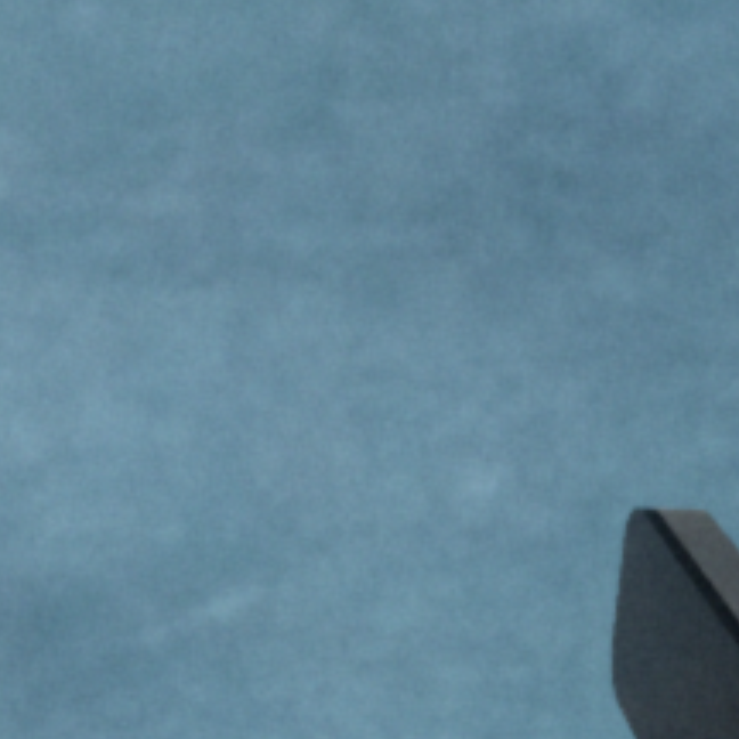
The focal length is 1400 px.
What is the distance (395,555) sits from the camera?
339 millimetres

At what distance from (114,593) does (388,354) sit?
8.9cm

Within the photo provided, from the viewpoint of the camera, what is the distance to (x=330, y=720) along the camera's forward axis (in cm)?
35.0

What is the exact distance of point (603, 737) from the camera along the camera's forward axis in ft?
1.173

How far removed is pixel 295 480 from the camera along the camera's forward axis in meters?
0.331

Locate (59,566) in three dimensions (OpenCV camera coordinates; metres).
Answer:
(-0.075, 0.048, 0.333)

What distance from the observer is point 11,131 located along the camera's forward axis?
0.992 ft

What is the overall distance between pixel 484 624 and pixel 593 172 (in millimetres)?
111

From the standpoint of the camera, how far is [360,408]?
328mm

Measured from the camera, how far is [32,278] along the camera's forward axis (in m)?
0.312

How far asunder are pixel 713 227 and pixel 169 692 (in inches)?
6.67

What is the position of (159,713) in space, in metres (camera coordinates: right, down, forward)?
(-0.053, 0.086, 0.346)

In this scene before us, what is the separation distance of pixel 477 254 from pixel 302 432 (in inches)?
2.25

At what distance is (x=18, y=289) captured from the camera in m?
0.313

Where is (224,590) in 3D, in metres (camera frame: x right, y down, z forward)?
(-0.035, 0.054, 0.338)

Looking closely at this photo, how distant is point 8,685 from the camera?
1.119ft
